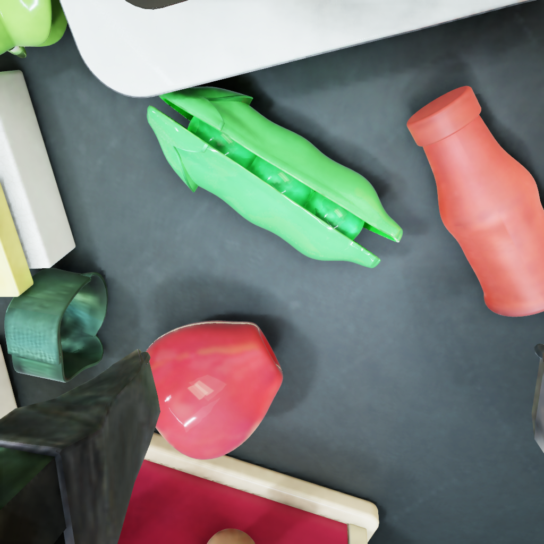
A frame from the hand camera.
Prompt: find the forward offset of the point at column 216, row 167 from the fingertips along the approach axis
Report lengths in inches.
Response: approx. 3.3 in

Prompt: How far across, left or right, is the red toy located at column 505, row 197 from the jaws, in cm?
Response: 5.9 cm to the right

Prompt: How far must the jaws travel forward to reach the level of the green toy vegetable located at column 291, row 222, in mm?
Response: approx. 79 mm

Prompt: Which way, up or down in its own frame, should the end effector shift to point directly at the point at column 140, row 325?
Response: down

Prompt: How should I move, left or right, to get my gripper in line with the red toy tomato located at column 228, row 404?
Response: left

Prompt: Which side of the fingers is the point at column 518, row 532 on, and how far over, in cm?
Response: 11.9 cm to the right

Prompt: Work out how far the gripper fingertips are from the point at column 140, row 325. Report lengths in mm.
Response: approx. 153 mm

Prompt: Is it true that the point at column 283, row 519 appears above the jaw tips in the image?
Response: no

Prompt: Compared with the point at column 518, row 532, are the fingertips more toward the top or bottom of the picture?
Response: top

